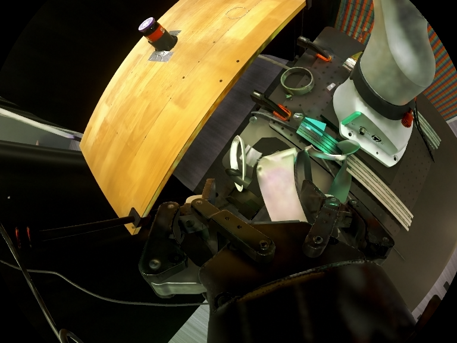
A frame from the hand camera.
Input: how far from the ring @ [296, 92] are the gripper tips right now
[a] 303 mm [b] 73 mm [c] 36 mm [d] 149 mm
Output: [a]
Input: Determine the lateral and vertical displacement of the end effector required to align it with pixel [407, 103] in the tool frame.
[a] right by 258 mm, then down by 120 mm [b] left by 258 mm, then up by 120 mm [c] right by 258 mm, then up by 120 mm [d] left by 258 mm, then down by 120 mm
Output: [c]
Input: I need to line up with pixel [268, 148]. How far sideways?
[a] right by 66 mm [b] left by 66 mm
Output: [a]
Input: How close are the fingertips to pixel [324, 75], distance-wise?
[a] 388 mm [b] 728 mm
Output: [a]
Input: How far forward of the tool tip is pixel [268, 148], along the tool axis?
[a] 230 mm [b] 365 mm [c] 920 mm [d] 580 mm
Output: [a]
Input: How far forward until the jaws are level with pixel [407, 103]?
[a] 44 mm [b] 26 mm
Output: [b]
